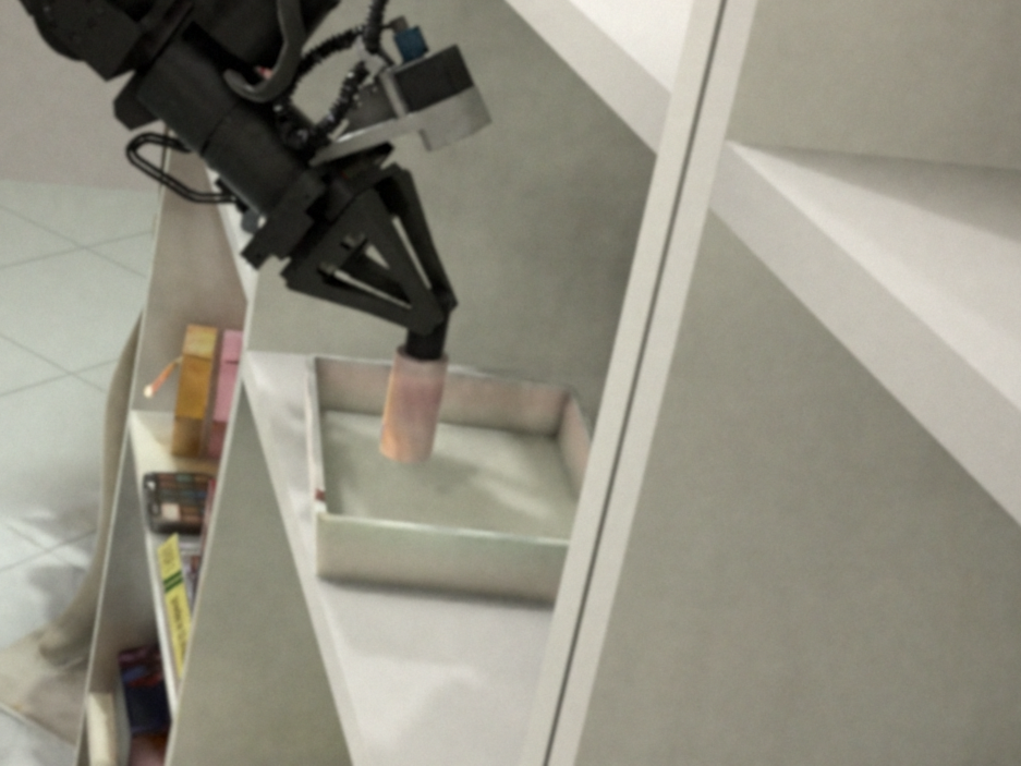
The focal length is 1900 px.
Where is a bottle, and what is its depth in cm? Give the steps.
Pixel: (411, 397)
Edge pixels: (391, 370), (445, 380)
Size in the image = √((445 - 391)² + (380 - 370)²) = 55 px
Physical size ≈ 3.0 cm
Depth = focal length · physical size / size in the image = 1900 · 3.0 / 55 = 103.6 cm
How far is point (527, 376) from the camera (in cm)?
127.9
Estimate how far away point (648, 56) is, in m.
0.59
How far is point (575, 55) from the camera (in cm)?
64.4
